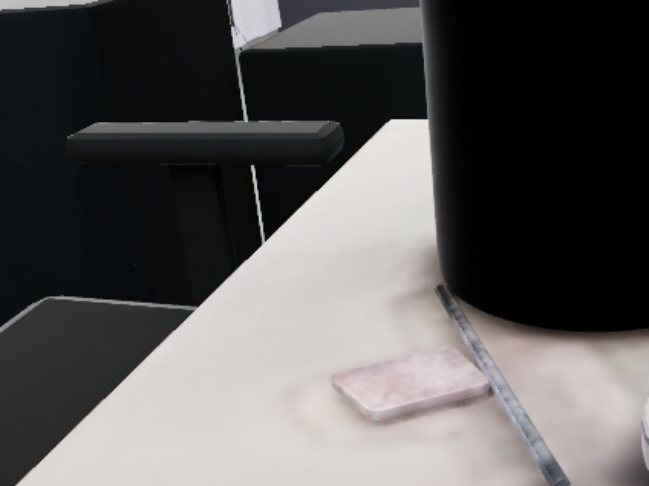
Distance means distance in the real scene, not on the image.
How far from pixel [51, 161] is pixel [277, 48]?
427 mm

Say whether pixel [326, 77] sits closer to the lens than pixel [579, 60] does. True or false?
False

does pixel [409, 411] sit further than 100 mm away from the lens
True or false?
True

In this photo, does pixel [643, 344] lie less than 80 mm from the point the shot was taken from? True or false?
False

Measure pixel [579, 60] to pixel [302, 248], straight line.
94 mm

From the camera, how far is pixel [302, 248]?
209 mm

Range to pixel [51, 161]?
1156 mm

